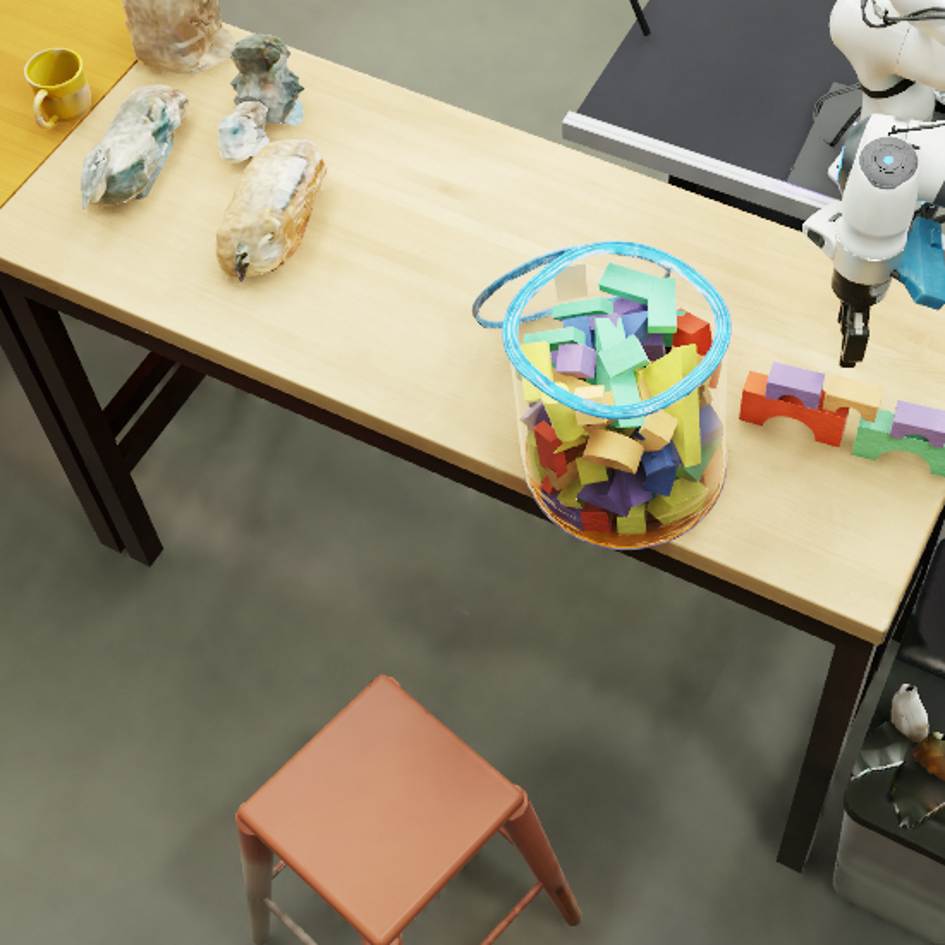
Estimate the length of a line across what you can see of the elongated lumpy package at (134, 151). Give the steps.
Physical span ~ 10.8 cm
Endpoints: (104, 135), (162, 166)
Apparent span = sqrt((162 - 104)**2 + (166 - 135)**2) = 66 px
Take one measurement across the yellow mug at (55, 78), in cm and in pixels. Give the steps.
Physical span ~ 11.9 cm
Endpoints: (48, 49), (66, 121)
Apparent span = sqrt((66 - 48)**2 + (121 - 49)**2) = 74 px
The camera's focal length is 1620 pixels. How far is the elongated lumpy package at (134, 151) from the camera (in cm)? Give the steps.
Depth = focal length * physical span / apparent span = 1620 * 10.8 / 66 = 265.1 cm
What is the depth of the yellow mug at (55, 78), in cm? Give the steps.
Depth = focal length * physical span / apparent span = 1620 * 11.9 / 74 = 260.5 cm
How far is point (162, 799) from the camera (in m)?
3.057
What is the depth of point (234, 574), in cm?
332.5
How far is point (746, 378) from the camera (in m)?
2.272
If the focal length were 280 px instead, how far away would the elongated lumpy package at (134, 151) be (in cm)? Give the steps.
Depth = focal length * physical span / apparent span = 280 * 10.8 / 66 = 45.8 cm
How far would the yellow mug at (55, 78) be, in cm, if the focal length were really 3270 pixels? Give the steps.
Depth = focal length * physical span / apparent span = 3270 * 11.9 / 74 = 525.9 cm
